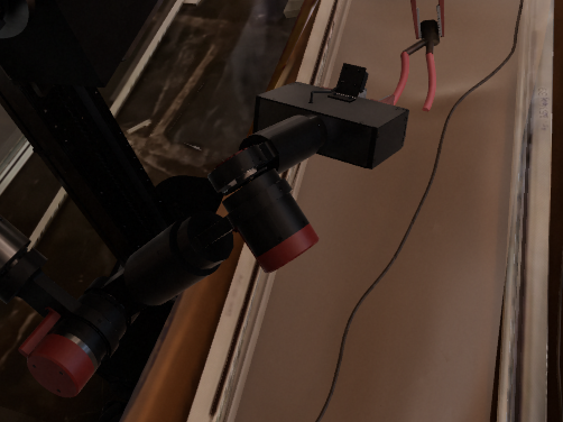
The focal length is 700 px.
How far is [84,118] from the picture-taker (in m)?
1.34

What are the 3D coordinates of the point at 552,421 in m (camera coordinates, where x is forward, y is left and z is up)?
(0.777, -0.290, -0.222)

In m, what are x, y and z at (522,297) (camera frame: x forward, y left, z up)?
(0.835, -0.282, -0.100)

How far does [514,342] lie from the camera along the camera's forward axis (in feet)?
2.66

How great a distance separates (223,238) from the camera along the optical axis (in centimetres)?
65.6

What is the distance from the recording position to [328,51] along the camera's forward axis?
1.15 meters

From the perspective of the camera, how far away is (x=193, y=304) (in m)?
0.94

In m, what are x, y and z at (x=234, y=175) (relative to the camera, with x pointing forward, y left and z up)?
(0.571, 0.038, 0.030)

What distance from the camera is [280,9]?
2665 millimetres

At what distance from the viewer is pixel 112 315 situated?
748 mm

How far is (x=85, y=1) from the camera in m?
0.85

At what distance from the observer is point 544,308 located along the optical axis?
2.705 feet
